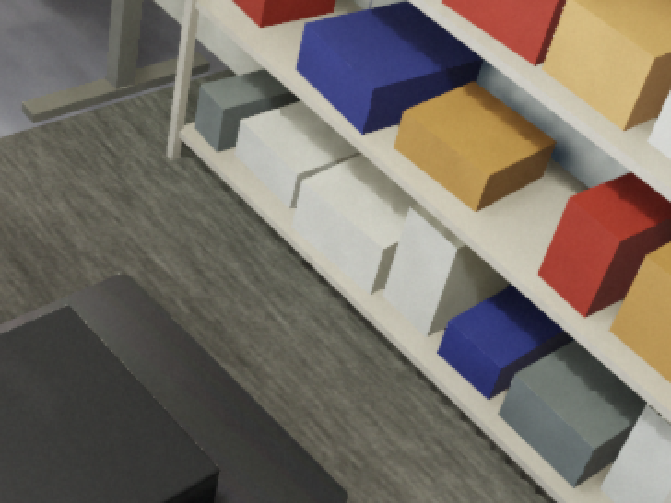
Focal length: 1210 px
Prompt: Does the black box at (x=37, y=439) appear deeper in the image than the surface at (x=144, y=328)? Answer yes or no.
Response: No.

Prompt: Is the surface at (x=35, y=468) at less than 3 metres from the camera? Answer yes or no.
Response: Yes.

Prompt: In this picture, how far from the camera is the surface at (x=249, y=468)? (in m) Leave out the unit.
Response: 1.91

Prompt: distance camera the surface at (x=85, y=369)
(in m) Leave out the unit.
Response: 1.87

